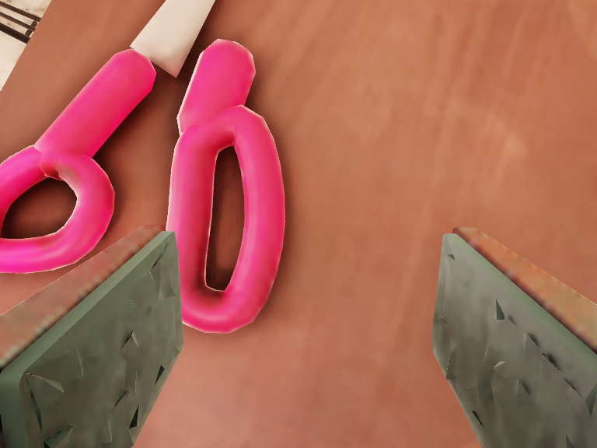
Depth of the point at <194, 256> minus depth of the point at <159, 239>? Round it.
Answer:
The range offset of the point at <194, 256> beyond the point at <159, 239> is 6 centimetres.
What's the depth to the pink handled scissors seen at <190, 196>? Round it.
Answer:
The pink handled scissors seen at <190, 196> sit 13 centimetres from the camera.
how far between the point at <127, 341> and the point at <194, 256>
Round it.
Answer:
The real-world distance between the point at <127, 341> and the point at <194, 256> is approximately 7 centimetres.
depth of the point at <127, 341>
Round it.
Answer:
As far as I can tell, the point at <127, 341> is 6 centimetres from the camera.
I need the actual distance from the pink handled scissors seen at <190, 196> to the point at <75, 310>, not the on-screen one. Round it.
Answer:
Taking depth into account, the pink handled scissors seen at <190, 196> and the point at <75, 310> are 8 centimetres apart.
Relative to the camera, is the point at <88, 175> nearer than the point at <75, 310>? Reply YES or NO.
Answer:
NO
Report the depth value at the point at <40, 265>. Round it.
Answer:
Measured from the camera, the point at <40, 265> is 13 centimetres away.
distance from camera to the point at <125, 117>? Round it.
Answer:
Measured from the camera, the point at <125, 117> is 14 centimetres away.
